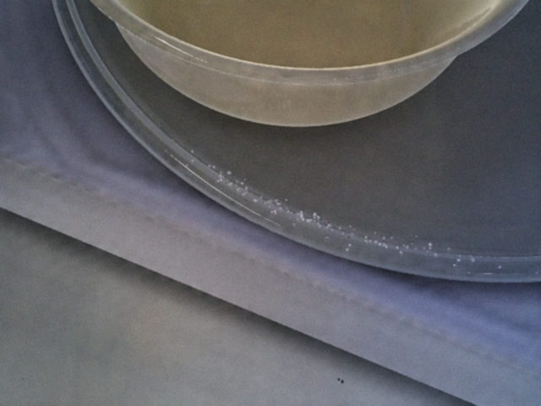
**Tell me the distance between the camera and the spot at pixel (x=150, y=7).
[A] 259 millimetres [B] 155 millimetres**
A

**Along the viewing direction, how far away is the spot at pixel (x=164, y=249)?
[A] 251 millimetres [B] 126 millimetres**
A

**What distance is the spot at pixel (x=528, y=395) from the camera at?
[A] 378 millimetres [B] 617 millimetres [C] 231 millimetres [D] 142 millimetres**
C

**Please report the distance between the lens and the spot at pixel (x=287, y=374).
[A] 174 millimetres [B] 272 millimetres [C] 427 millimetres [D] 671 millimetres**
B

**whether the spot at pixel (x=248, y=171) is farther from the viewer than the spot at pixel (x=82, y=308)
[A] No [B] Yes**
A

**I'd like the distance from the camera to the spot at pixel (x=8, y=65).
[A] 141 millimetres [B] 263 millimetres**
B

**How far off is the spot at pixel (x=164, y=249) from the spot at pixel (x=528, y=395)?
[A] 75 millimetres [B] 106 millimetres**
B

